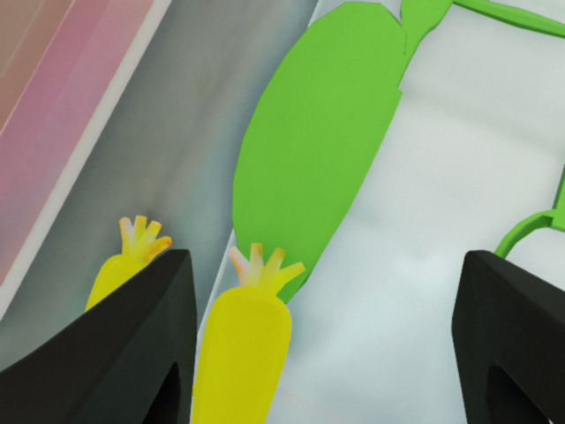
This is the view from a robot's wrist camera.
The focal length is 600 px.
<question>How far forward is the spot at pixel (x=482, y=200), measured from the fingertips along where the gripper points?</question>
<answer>Still 1.5 centimeters.</answer>
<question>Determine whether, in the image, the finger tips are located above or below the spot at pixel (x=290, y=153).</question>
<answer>The finger tips appear below the spot at pixel (x=290, y=153) in the image.</answer>
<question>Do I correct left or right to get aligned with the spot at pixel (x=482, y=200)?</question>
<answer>Should be right.</answer>
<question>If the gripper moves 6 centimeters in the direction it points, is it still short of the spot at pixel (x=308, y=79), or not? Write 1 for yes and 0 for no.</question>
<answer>0</answer>
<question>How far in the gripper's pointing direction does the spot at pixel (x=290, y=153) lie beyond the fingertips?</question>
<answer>Approximately 1.9 centimeters.</answer>
